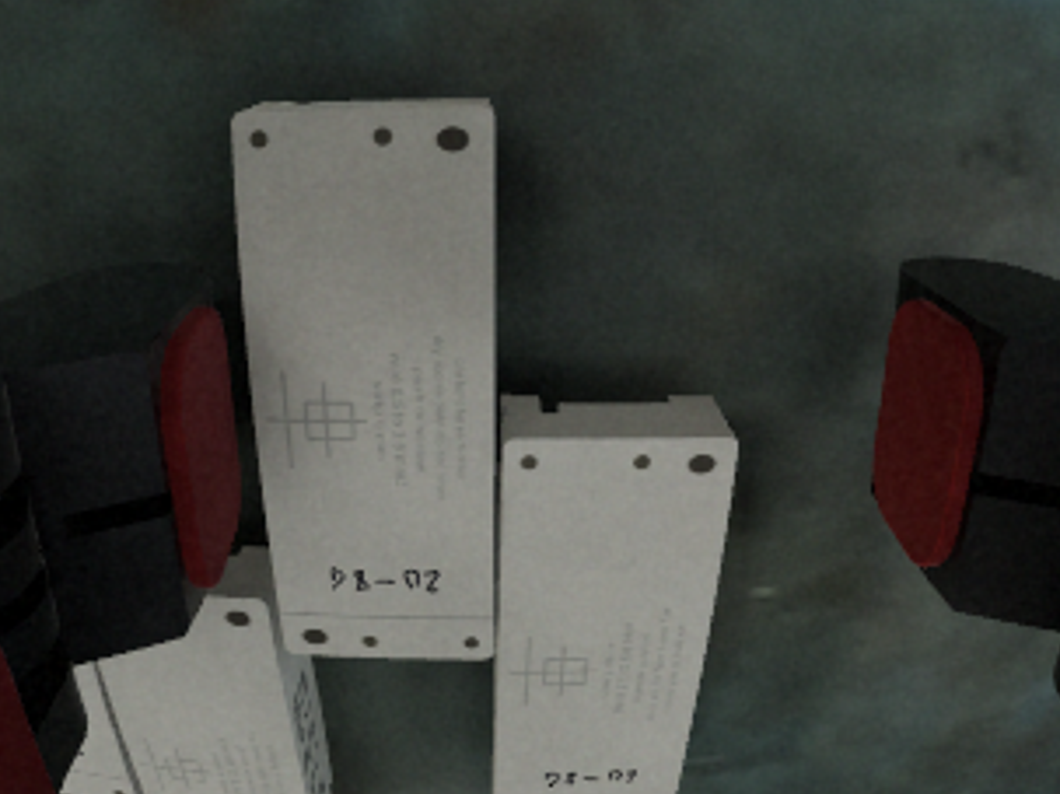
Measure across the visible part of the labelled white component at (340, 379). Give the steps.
Actual span ≈ 3.6 cm
Opposite edges: (249, 379), (493, 379)
Apparent span = 493 - 249 = 244 px
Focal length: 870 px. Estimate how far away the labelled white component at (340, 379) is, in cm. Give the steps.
Depth = focal length · actual span / apparent span = 870 · 3.6 / 244 = 12.8 cm
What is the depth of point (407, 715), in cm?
17.4
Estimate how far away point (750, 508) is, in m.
0.16
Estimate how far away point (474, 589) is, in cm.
13.6
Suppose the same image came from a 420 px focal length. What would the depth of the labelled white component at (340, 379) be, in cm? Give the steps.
Depth = focal length · actual span / apparent span = 420 · 3.6 / 244 = 6.2 cm
